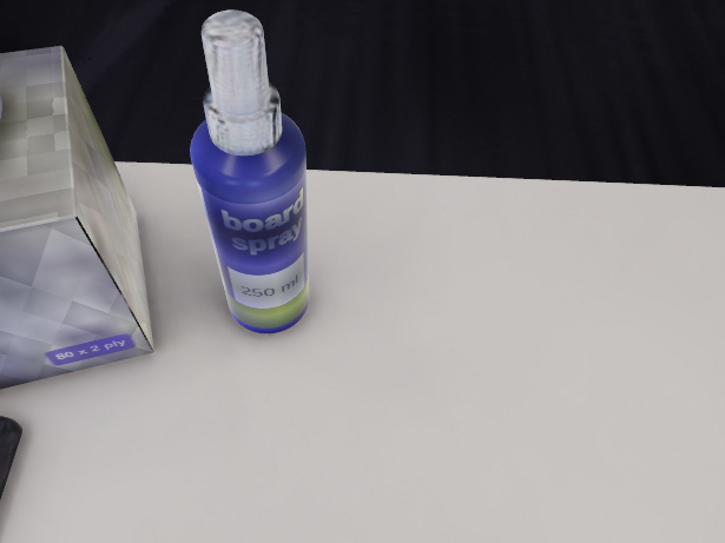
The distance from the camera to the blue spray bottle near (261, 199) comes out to 25 cm.
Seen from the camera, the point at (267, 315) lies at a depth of 33 cm.
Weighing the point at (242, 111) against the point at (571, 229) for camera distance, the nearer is the point at (242, 111).
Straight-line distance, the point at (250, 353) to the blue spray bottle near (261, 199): 13 cm.
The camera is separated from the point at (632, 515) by 31 cm.
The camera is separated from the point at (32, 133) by 25 cm.
